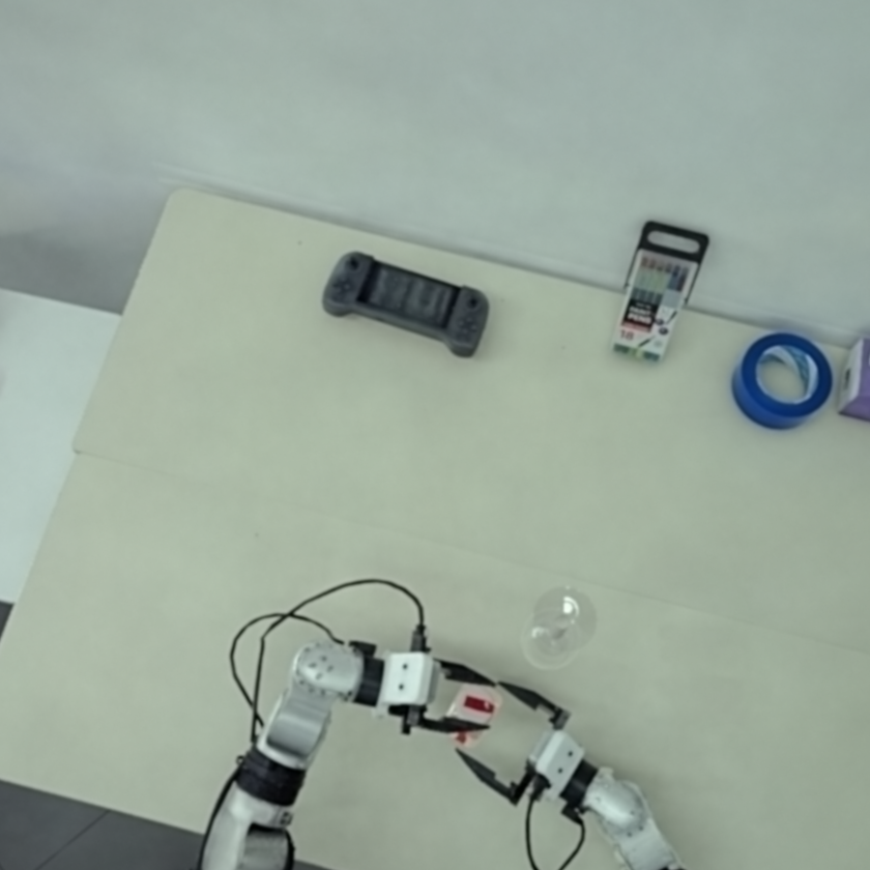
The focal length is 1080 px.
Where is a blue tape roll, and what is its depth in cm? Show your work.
Pixel: (817, 384)
Endpoints: (746, 416), (816, 345)
Span in pixels = √((816 − 746)² + (416 − 345)²) = 100 px
True span ≈ 12.8 cm
Distance = focal length × true span ÷ span in pixels = 1080 × 12.8 ÷ 100 = 138.2 cm
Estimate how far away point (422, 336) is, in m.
1.399
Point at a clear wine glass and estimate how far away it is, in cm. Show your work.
Pixel: (549, 635)
Endpoints: (534, 606), (579, 648)
Span in pixels = √((579 − 534)² + (648 − 606)²) = 62 px
True span ≈ 6.3 cm
Distance = focal length × true span ÷ span in pixels = 1080 × 6.3 ÷ 62 = 109.7 cm
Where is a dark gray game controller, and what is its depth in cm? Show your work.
Pixel: (390, 291)
Endpoints: (328, 278), (485, 328)
Span in pixels = √((485 − 328)² + (328 − 278)²) = 165 px
True span ≈ 21.4 cm
Distance = focal length × true span ÷ span in pixels = 1080 × 21.4 ÷ 165 = 140.1 cm
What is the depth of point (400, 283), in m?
1.408
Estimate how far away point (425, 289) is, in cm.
140.6
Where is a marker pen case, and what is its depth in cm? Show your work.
Pixel: (665, 274)
Endpoints: (624, 282), (687, 302)
Span in pixels = √((687 − 624)² + (302 − 282)²) = 66 px
True span ≈ 8.5 cm
Distance = focal length × true span ÷ span in pixels = 1080 × 8.5 ÷ 66 = 139.1 cm
